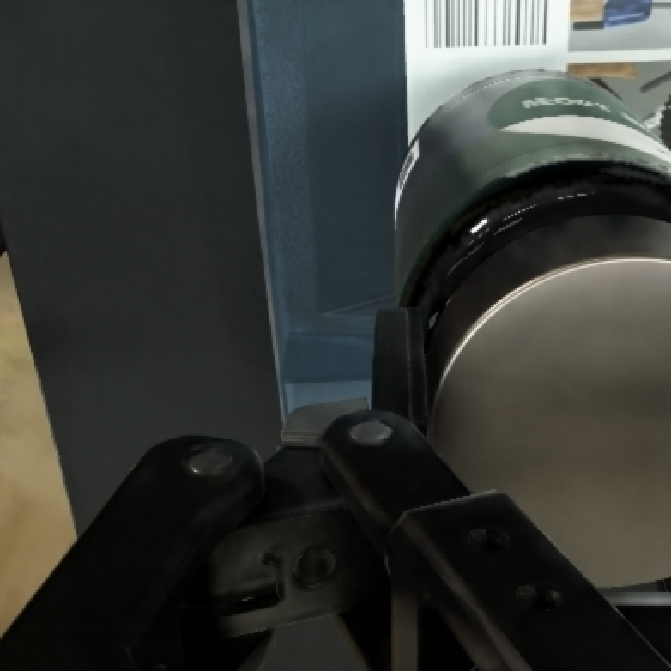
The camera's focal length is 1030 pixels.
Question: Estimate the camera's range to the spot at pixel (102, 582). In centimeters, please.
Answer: 9.6 centimeters.

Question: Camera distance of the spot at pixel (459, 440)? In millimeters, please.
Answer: 147 millimeters.

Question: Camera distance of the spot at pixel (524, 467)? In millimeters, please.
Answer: 148 millimeters.

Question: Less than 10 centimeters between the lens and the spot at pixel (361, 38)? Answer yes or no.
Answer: No.

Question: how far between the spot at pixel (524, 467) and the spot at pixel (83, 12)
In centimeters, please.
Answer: 26.0 centimeters.

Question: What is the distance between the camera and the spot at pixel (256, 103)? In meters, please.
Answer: 0.268 meters.

